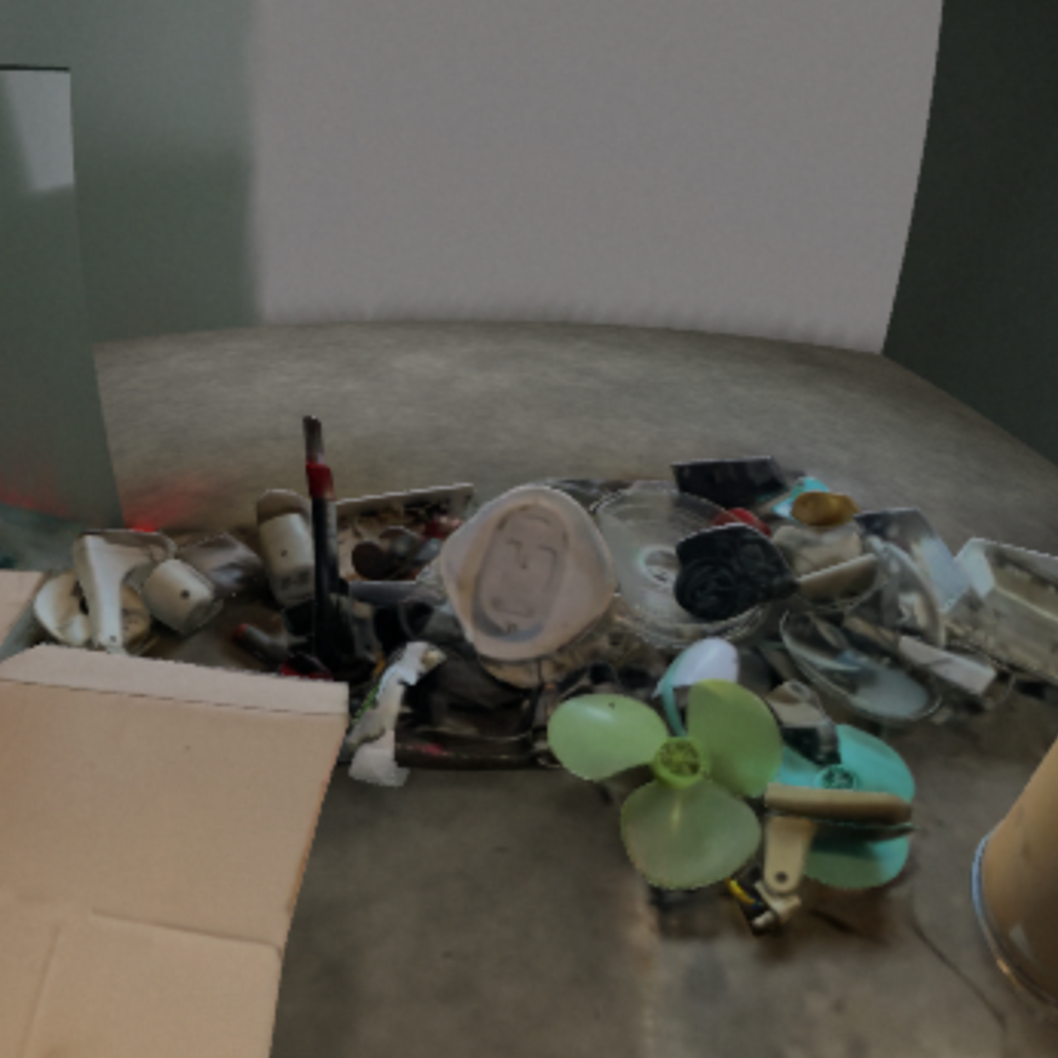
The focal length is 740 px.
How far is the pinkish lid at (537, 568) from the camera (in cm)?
124.1
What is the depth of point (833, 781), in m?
1.070
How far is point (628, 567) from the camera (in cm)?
144.4
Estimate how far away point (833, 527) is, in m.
1.483
